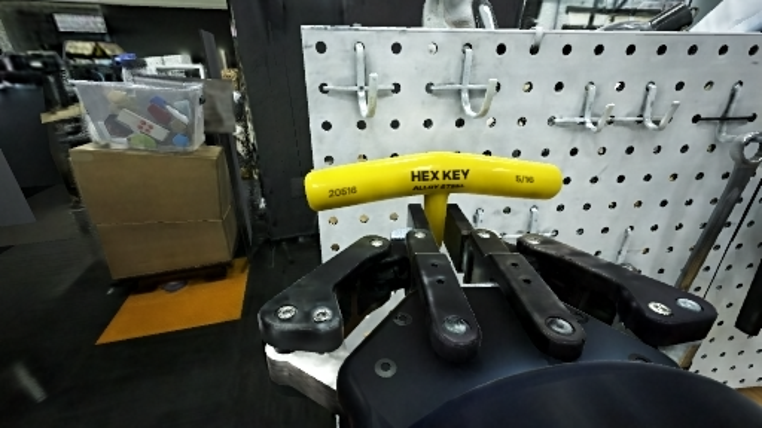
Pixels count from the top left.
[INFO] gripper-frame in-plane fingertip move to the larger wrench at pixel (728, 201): 26 centimetres right, then 2 centimetres down
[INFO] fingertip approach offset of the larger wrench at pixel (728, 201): 7 centimetres
